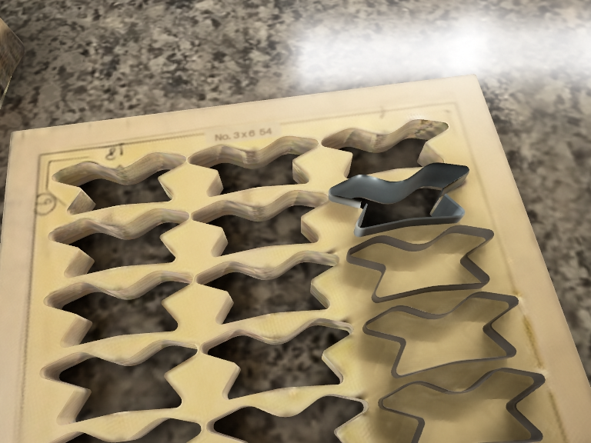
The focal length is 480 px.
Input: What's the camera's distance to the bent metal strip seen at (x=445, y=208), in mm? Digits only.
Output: 212
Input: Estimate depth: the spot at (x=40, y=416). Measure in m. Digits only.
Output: 0.179
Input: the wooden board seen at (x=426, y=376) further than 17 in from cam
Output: no
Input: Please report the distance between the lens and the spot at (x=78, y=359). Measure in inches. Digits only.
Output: 7.8
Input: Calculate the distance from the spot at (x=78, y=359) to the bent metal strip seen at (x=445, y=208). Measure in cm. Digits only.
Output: 16.9
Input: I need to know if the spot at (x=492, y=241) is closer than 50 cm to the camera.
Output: yes
